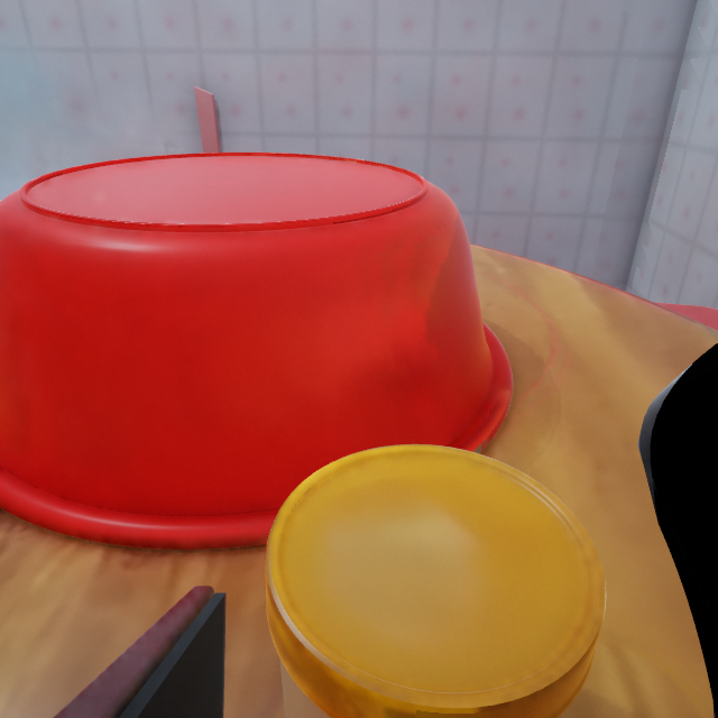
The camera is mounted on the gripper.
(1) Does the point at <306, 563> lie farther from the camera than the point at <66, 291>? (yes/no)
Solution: No
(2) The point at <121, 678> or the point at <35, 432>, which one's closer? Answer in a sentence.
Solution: Between the point at <35, 432> and the point at <121, 678>, the one closer to the camera is the point at <121, 678>.
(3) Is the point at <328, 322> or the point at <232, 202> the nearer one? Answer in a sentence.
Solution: Of the point at <232, 202> and the point at <328, 322>, the one nearer the lens is the point at <328, 322>.
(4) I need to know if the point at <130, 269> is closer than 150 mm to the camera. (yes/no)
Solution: No
